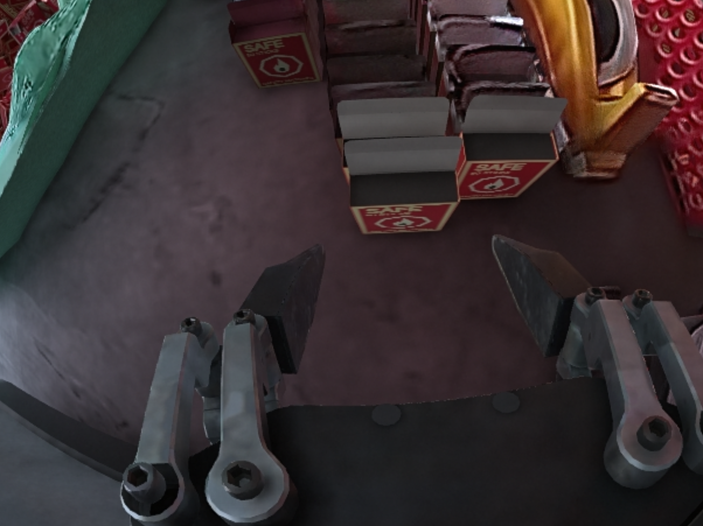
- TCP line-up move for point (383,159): 1 centimetre left, then 3 centimetres up
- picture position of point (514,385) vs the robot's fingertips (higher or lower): lower
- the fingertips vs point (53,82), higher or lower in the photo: lower
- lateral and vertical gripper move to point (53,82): 31 centimetres left, then 11 centimetres up
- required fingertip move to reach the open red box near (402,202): 0 centimetres left, then 0 centimetres up, then 4 centimetres forward
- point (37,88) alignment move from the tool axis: 33 centimetres left, then 11 centimetres up
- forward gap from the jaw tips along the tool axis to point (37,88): 8 centimetres
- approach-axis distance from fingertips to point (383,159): 4 centimetres
